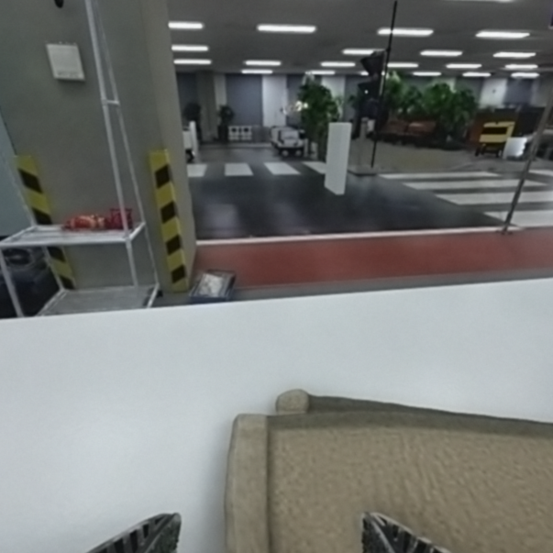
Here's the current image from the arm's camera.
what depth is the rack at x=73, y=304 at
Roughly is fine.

164 centimetres

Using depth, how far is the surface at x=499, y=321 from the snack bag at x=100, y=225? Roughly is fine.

162 centimetres

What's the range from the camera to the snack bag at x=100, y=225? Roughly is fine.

149 centimetres

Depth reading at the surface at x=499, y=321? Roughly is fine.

25 centimetres

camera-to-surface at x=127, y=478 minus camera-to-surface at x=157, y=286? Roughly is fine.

-169 centimetres

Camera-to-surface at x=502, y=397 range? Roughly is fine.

18 centimetres

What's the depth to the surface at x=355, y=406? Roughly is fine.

16 centimetres

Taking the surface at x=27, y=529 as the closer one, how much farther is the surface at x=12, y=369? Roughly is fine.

8 centimetres

